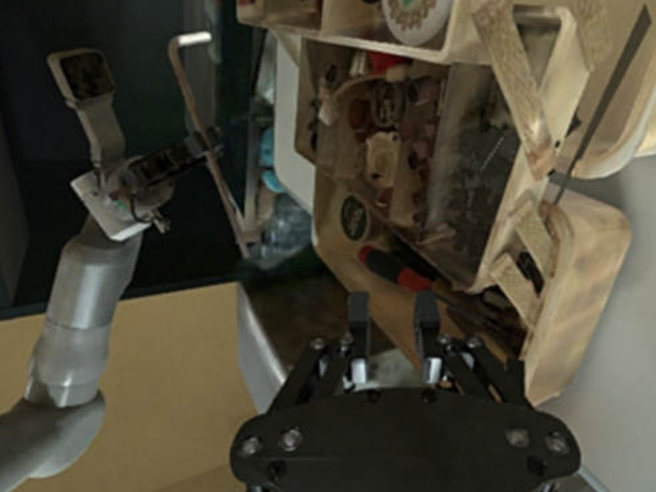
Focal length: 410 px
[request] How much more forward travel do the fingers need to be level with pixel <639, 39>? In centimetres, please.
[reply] 10.9 centimetres
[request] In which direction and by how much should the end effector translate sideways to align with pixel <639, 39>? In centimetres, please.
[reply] right 13.4 centimetres
